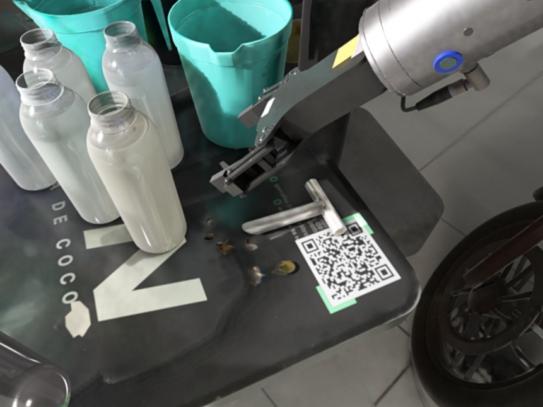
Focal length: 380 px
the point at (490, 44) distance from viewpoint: 191mm
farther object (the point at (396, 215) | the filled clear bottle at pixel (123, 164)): the point at (396, 215)
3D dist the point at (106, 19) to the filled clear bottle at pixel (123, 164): 269mm
